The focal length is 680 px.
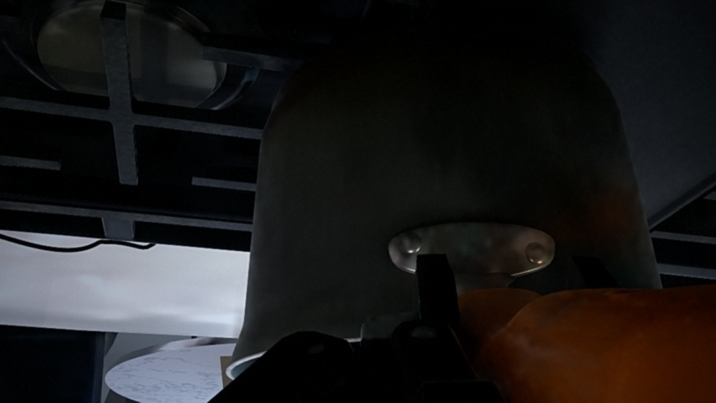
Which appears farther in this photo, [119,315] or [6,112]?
[119,315]

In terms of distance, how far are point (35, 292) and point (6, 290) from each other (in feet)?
0.087

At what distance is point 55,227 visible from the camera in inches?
19.18

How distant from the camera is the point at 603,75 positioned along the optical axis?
0.332 metres

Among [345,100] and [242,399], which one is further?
[345,100]

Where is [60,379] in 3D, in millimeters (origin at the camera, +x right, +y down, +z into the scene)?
(-444, 266, 1015)

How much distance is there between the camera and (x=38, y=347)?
1.037 meters

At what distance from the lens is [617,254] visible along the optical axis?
23.7 centimetres

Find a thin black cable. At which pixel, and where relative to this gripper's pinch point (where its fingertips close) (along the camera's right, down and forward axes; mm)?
(38,247), offset (-260, 9, 310)

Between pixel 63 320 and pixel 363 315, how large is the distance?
0.657 meters

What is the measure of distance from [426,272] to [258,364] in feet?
0.173

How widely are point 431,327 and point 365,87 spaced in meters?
0.150

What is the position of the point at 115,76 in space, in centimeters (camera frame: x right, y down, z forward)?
(-11.6, -5.9, 32.3)

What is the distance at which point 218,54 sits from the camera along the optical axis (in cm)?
31.0

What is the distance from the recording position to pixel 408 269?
22.0 centimetres

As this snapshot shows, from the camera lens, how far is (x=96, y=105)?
348 mm

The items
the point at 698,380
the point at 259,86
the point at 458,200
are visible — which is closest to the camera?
the point at 698,380

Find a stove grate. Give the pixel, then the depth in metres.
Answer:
[134,110], 0.352 metres

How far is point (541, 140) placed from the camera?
242mm
